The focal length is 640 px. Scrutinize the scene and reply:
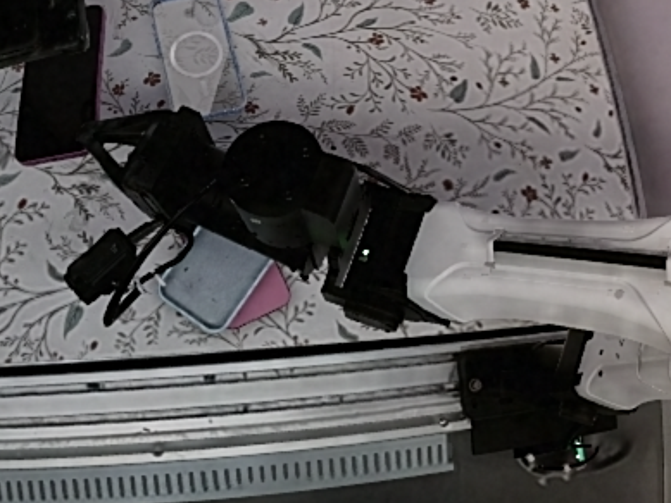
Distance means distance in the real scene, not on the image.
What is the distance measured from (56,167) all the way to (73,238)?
7.4cm

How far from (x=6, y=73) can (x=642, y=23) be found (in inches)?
30.32

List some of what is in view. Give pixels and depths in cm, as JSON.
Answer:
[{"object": "clear phone case", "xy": [195, 76], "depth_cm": 61.9}]

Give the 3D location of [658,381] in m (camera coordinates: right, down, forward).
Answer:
(0.210, 0.081, 0.371)

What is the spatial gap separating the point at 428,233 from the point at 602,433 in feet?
1.403

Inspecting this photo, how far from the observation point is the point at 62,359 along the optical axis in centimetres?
54.7

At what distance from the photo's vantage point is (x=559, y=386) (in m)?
0.508

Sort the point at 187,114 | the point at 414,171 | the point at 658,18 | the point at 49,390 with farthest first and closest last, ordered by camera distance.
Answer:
the point at 658,18 > the point at 414,171 > the point at 49,390 > the point at 187,114

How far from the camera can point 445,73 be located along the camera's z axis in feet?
2.243

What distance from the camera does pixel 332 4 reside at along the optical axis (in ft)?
2.200

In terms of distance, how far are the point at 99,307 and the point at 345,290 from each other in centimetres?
28.1

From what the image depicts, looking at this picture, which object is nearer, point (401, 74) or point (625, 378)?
point (625, 378)

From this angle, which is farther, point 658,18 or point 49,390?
point 658,18

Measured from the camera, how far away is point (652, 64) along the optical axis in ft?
2.413

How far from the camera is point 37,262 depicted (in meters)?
0.557

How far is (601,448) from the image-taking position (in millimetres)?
647

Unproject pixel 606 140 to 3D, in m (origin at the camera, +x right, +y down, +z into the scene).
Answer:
(0.328, -0.137, 0.717)

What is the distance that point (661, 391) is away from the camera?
0.391m
